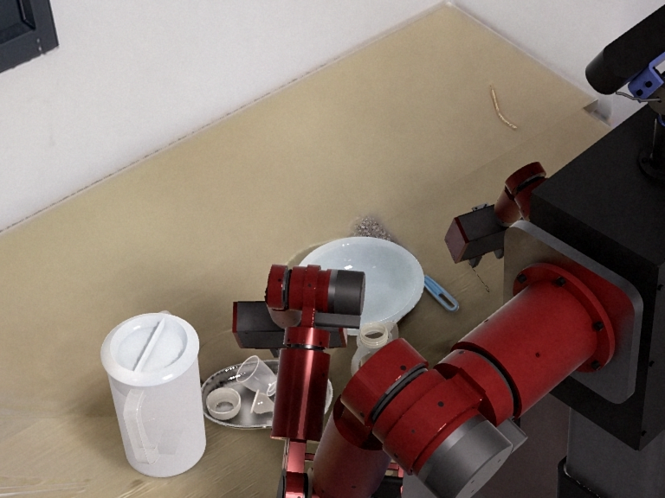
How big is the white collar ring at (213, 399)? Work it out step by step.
Real size ≈ 5.2 cm
Edge pixels: (206, 403), (240, 403)
Apparent size = 240 - 206 = 34 px
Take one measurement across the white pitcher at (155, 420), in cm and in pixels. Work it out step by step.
Real size ≈ 11.9 cm
Edge pixels: (119, 428), (203, 412)
Apparent size = √((203 - 119)² + (428 - 412)²) = 86 px
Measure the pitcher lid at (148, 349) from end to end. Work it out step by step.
Real size ≈ 13.4 cm
Edge pixels: (101, 349), (198, 349)
Apparent size = 198 - 101 = 97 px
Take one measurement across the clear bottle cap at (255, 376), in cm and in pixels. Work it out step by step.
Real size ≈ 6.5 cm
Edge pixels: (242, 363), (273, 394)
Apparent size = √((273 - 242)² + (394 - 363)²) = 44 px
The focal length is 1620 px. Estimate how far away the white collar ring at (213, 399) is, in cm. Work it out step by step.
Distance = focal length × real size / apparent size = 1620 × 5.2 / 34 = 247.8 cm
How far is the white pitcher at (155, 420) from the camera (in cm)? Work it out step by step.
Distance = focal length × real size / apparent size = 1620 × 11.9 / 86 = 224.2 cm
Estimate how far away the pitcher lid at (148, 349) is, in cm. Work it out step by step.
Distance = focal length × real size / apparent size = 1620 × 13.4 / 97 = 223.8 cm
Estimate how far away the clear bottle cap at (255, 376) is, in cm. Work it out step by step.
Distance = focal length × real size / apparent size = 1620 × 6.5 / 44 = 239.3 cm
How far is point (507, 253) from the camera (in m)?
1.878
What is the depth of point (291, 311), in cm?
209.9
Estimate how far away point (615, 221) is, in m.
1.805
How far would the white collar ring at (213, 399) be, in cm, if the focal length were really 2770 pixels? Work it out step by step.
Distance = focal length × real size / apparent size = 2770 × 5.2 / 34 = 423.6 cm
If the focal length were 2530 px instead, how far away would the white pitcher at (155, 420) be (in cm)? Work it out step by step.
Distance = focal length × real size / apparent size = 2530 × 11.9 / 86 = 350.1 cm
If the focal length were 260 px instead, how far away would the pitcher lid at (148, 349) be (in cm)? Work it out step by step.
Distance = focal length × real size / apparent size = 260 × 13.4 / 97 = 35.9 cm
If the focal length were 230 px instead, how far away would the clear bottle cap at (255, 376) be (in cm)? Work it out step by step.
Distance = focal length × real size / apparent size = 230 × 6.5 / 44 = 34.0 cm
